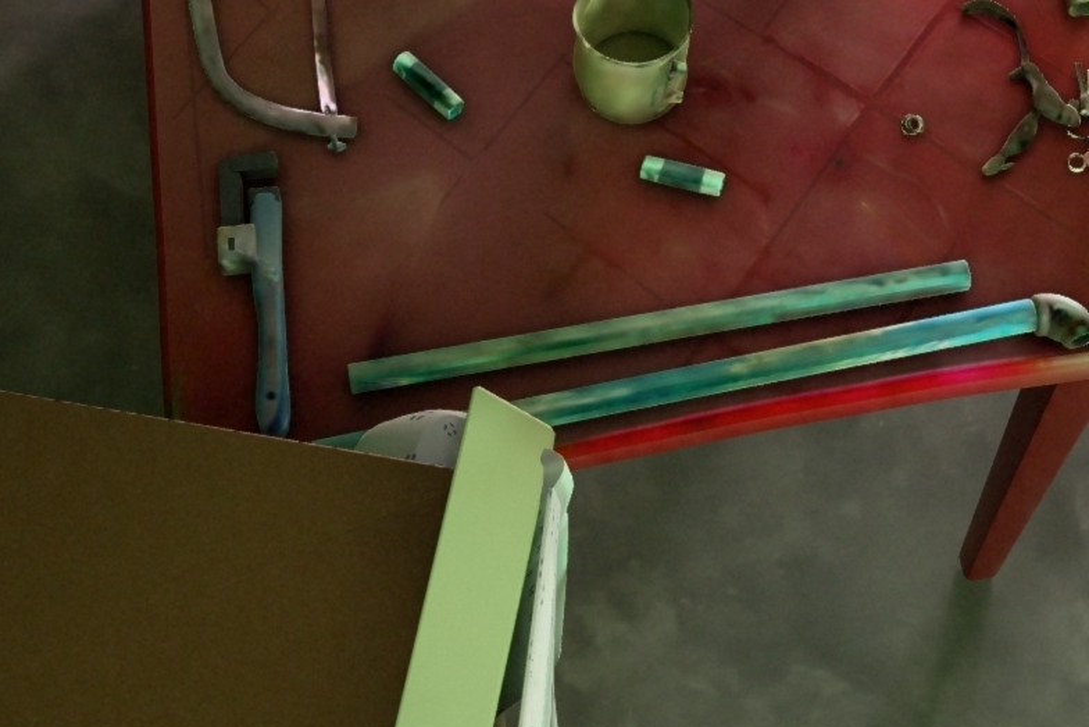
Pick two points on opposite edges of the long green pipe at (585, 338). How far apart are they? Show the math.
Real size: about 51.8 cm
Endpoints: (348, 379), (969, 274)
Size in pixels = sqrt((969 - 348)^2 + (379 - 274)^2) = 630 px
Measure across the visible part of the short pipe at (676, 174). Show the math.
Real size: about 7.0 cm
Endpoints: (642, 166), (722, 185)
Size in pixels = sqrt((722 - 642)^2 + (185 - 166)^2) = 82 px
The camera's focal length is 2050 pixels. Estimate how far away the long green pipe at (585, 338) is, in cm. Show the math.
Depth = focal length * real size / size in pixels = 2050 * 51.8 / 630 = 168.6 cm
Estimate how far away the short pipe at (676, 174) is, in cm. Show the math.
Depth = focal length * real size / size in pixels = 2050 * 7.0 / 82 = 175.0 cm
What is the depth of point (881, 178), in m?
1.750
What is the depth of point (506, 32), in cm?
182.8
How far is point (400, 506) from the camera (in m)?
1.377
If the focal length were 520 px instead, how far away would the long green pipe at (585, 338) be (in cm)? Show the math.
Depth = focal length * real size / size in pixels = 520 * 51.8 / 630 = 42.8 cm
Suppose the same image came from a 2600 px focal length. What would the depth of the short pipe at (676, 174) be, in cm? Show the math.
Depth = focal length * real size / size in pixels = 2600 * 7.0 / 82 = 222.0 cm
